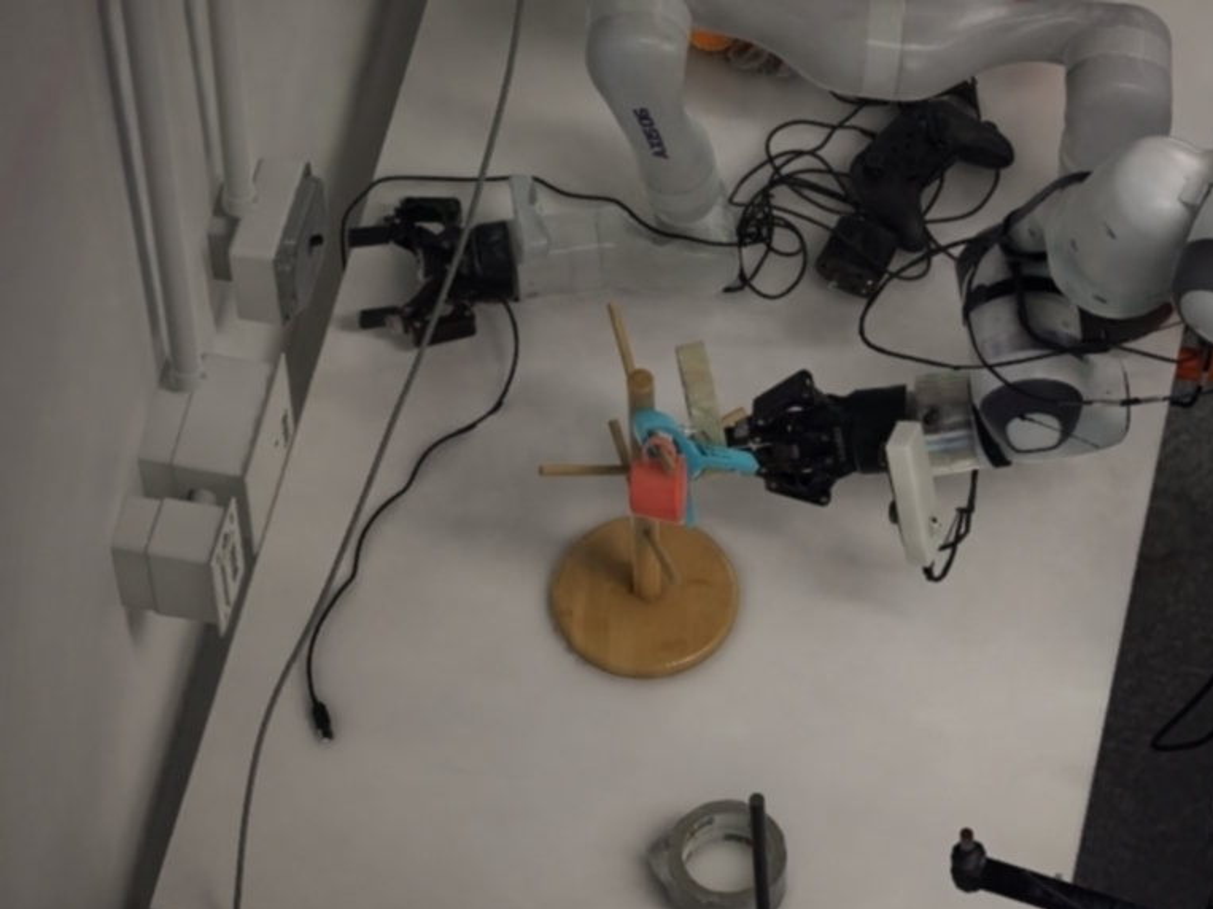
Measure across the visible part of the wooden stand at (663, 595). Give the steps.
Actual span: about 16.4 cm
Endpoints: (552, 595), (739, 595)
Apparent span = 739 - 552 = 187 px
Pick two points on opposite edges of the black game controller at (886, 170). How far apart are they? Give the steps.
Actual span: about 7.6 cm
Endpoints: (850, 164), (931, 179)
Apparent span = sqrt((931 - 850)^2 + (179 - 164)^2) = 82 px
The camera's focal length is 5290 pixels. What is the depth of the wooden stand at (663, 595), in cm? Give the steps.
Distance = focal length * actual span / apparent span = 5290 * 16.4 / 187 = 463.9 cm
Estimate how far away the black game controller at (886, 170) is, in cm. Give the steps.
Distance = focal length * actual span / apparent span = 5290 * 7.6 / 82 = 490.3 cm
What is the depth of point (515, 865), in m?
4.499
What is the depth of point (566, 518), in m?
4.686
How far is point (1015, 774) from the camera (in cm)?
455.2
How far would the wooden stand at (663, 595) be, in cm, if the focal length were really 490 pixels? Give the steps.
Distance = focal length * actual span / apparent span = 490 * 16.4 / 187 = 43.0 cm
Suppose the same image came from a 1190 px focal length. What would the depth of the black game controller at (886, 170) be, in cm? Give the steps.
Distance = focal length * actual span / apparent span = 1190 * 7.6 / 82 = 110.3 cm
